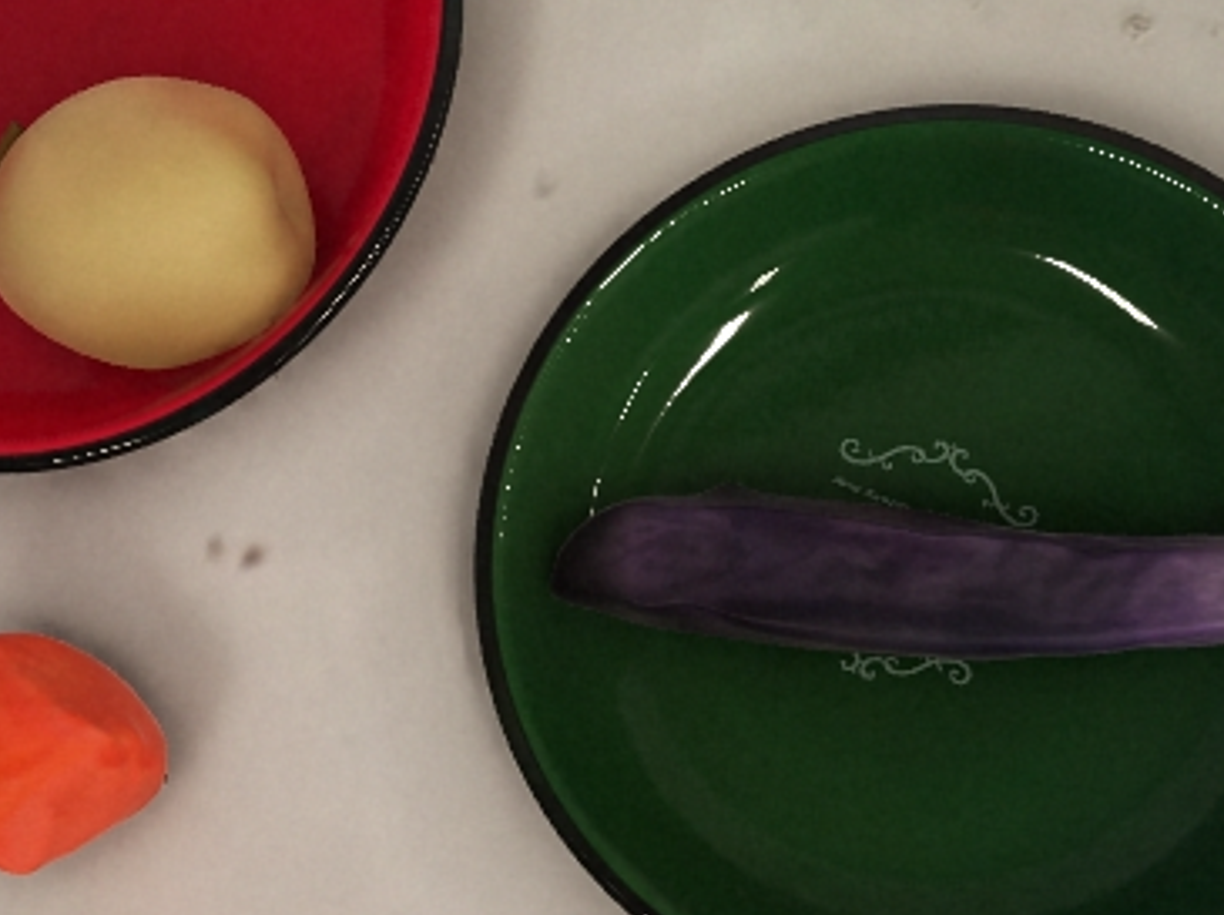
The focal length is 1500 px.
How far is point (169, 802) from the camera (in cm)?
42.0
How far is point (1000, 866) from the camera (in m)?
0.373
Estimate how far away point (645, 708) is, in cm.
39.4
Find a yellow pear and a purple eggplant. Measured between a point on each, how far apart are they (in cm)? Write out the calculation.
Yellow pear: pixel (119, 209), depth ≈ 37.2 cm
Purple eggplant: pixel (1108, 591), depth ≈ 34.8 cm
Gap across the image ≈ 25.5 cm
Depth gap = 37.2 − 34.8 = 2.4 cm
Straight-line distance = √(gap across the image² + depth gap²) = √(25.5² + 2.4²) = 25.6 cm
